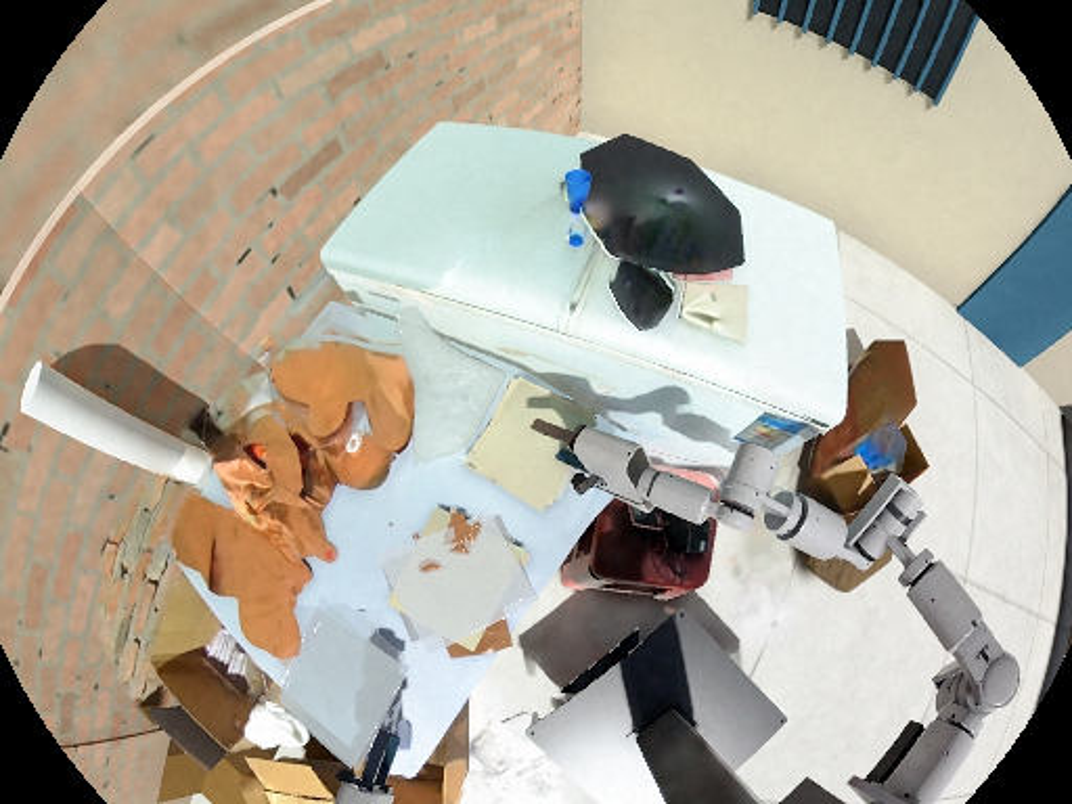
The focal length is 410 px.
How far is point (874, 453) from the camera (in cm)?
107.6
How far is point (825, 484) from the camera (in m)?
1.307
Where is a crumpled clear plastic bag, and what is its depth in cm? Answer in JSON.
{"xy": [465, 386], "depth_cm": 73.2}
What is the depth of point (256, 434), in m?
0.739
